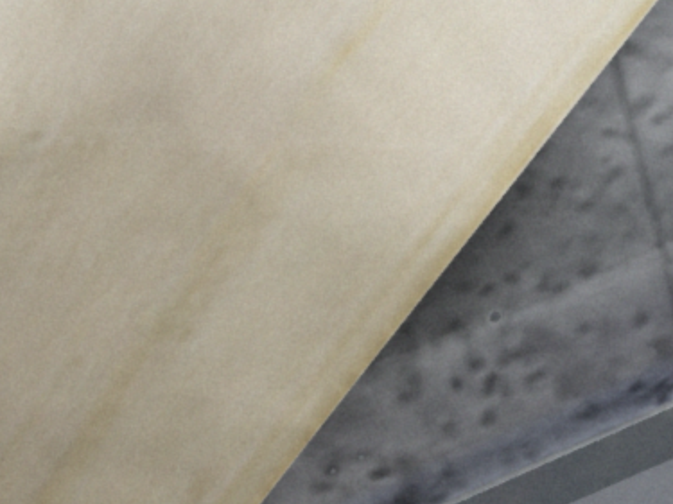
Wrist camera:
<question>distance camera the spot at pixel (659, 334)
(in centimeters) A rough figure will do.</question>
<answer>Seen from the camera, the spot at pixel (659, 334) lies at a depth of 14 cm.</answer>
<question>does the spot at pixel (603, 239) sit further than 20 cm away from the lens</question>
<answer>No.</answer>
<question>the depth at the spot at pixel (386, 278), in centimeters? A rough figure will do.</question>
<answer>The camera is separated from the spot at pixel (386, 278) by 11 cm.</answer>
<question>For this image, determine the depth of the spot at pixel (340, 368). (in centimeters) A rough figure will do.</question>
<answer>The distance between the lens and the spot at pixel (340, 368) is 11 cm.</answer>
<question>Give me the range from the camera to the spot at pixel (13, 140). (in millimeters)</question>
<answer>The range from the camera to the spot at pixel (13, 140) is 96 mm.</answer>
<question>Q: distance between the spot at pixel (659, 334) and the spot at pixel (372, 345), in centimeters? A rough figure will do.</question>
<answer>The spot at pixel (659, 334) and the spot at pixel (372, 345) sit about 4 cm from each other.</answer>
